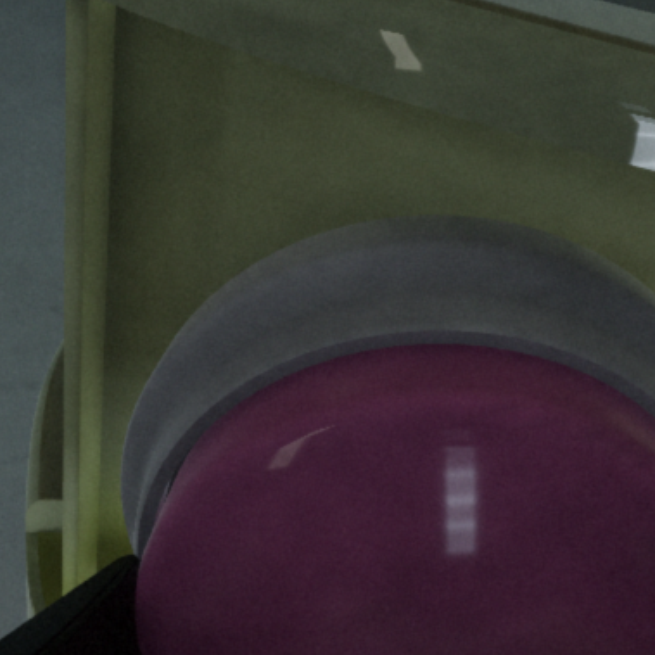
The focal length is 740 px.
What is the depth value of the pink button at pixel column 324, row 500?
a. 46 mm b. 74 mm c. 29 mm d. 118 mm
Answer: b
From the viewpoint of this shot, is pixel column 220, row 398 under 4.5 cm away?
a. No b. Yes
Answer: a
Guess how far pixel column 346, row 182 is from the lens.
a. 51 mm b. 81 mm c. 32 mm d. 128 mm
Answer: d
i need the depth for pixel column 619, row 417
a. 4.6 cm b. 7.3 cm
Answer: b
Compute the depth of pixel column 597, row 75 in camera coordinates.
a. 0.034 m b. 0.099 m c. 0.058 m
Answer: c
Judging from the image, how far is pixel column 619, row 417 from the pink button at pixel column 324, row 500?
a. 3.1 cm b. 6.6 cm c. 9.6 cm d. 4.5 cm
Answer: a
